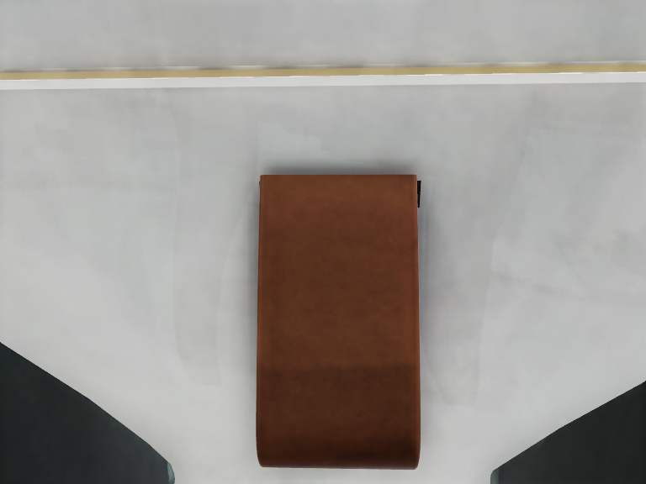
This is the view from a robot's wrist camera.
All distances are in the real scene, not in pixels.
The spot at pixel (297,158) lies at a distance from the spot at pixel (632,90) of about 42 mm.
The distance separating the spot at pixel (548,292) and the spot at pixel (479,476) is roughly 35 mm.
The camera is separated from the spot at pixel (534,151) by 64 mm.
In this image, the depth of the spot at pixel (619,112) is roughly 62 mm.
